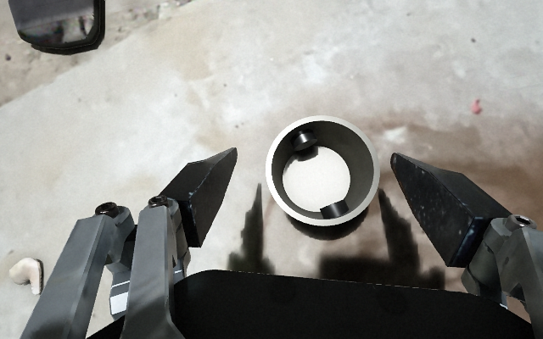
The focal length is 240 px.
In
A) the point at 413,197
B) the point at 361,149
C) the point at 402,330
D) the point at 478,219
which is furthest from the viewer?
the point at 361,149

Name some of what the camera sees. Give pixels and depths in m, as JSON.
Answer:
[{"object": "cream scrap", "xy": [30, 270], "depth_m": 0.180}, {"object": "piston", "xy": [328, 176], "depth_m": 0.165}]

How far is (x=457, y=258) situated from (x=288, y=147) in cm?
10.5

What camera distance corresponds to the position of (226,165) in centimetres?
11.2

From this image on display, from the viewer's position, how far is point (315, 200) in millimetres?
163

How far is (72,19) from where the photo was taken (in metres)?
0.241

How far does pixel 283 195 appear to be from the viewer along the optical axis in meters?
0.157

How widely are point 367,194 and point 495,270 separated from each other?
6.5 cm

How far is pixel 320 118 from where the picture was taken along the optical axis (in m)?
0.135

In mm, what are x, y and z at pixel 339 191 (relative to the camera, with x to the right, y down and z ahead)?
(47, 15, 162)

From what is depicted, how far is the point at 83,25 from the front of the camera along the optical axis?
24.3 centimetres

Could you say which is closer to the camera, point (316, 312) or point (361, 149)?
point (316, 312)

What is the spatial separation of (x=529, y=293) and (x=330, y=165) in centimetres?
12.7

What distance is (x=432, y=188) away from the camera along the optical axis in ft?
0.281

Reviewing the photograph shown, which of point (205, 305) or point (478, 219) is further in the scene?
point (478, 219)

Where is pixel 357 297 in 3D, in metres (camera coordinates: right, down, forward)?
(0.016, 0.023, 0.044)

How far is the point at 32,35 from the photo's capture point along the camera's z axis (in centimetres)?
24.6

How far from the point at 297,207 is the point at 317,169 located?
31mm
